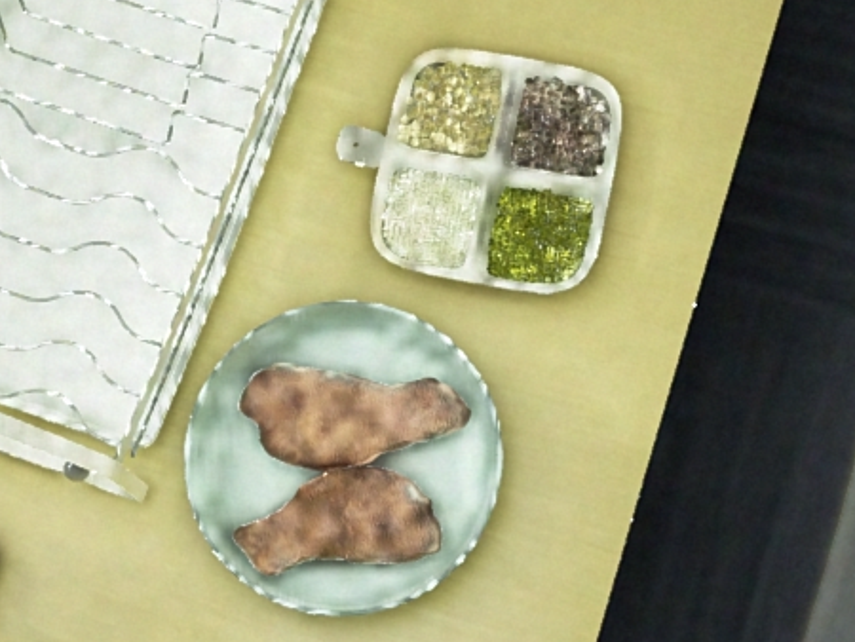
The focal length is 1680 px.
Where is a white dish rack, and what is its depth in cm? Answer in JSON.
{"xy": [71, 453], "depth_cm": 102.6}
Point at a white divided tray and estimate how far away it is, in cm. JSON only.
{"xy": [462, 156], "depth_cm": 115.6}
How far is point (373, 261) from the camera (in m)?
1.16
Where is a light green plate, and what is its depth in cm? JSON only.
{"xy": [211, 458], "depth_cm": 112.2}
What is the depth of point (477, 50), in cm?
118.3
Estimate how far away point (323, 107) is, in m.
1.18
